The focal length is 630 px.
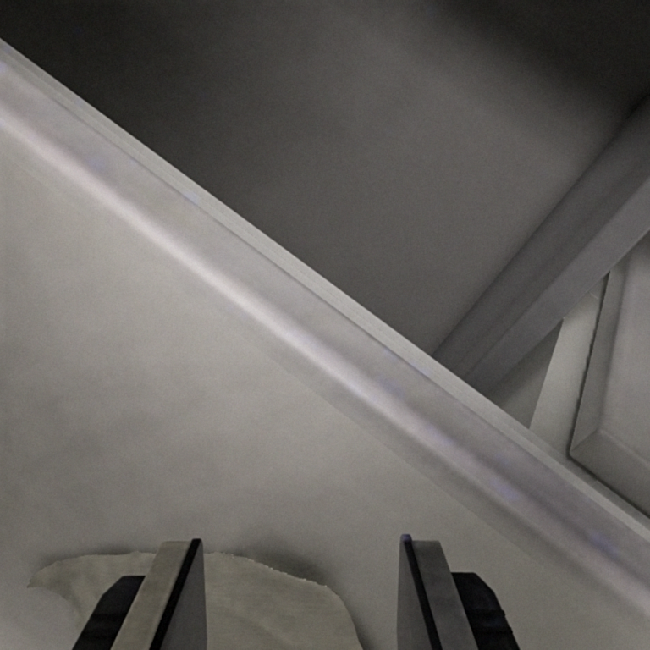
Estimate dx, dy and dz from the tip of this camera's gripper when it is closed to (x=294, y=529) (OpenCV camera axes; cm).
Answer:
(-0.7, 2.8, 11.9)

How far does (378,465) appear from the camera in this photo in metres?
0.194

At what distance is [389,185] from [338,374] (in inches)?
7.92

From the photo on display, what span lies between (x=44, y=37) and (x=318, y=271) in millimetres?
243

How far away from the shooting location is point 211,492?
0.789 ft

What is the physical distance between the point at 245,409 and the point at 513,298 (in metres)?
0.180

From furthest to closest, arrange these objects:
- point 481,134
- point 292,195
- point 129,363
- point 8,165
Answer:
point 292,195
point 481,134
point 129,363
point 8,165

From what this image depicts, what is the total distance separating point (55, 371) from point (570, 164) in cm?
25.8

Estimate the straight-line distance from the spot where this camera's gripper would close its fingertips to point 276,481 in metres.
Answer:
0.112

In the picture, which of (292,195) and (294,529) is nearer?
(294,529)

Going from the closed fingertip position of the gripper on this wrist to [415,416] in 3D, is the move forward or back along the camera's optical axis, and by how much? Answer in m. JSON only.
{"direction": "forward", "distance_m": 0.078}

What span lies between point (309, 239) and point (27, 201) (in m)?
0.214

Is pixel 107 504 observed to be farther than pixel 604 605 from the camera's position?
Yes

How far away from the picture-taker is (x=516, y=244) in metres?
0.344

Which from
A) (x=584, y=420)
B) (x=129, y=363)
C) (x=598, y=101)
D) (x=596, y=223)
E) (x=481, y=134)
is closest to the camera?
(x=129, y=363)

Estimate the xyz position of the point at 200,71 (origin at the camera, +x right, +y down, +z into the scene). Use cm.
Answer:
(-7.6, -15.4, 38.2)

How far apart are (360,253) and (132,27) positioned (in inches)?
7.80

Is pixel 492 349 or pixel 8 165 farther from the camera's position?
pixel 492 349

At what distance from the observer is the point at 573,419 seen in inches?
10.53

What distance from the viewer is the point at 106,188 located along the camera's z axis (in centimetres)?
19.7

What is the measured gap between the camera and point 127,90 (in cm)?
41.2

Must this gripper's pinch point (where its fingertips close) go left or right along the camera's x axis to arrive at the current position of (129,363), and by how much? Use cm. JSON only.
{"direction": "left", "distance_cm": 6.7}

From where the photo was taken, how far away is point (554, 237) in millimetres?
315

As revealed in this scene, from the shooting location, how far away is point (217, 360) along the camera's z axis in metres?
0.204

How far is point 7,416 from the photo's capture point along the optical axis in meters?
0.283

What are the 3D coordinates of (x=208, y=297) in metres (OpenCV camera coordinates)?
(-0.036, -0.008, 0.193)

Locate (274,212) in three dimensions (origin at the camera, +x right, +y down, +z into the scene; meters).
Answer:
(-0.032, -0.073, 0.405)
